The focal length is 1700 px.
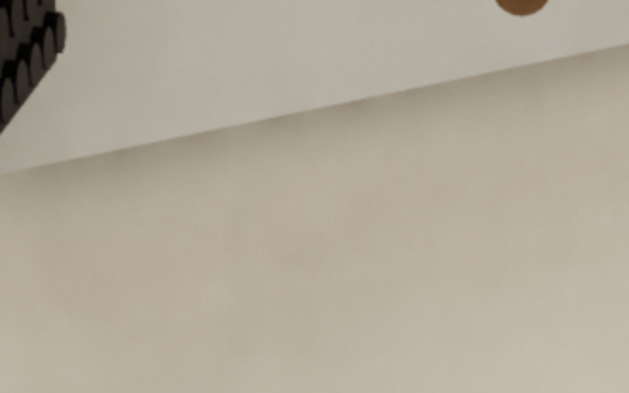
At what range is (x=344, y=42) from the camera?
194mm

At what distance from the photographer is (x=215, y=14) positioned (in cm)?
19.5

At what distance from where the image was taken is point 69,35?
197 mm

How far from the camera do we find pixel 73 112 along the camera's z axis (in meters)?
0.20

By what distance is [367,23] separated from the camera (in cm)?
19.3

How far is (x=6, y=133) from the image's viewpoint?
20.1 centimetres

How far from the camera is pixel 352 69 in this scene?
0.20m

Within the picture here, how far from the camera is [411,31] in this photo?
0.19 meters
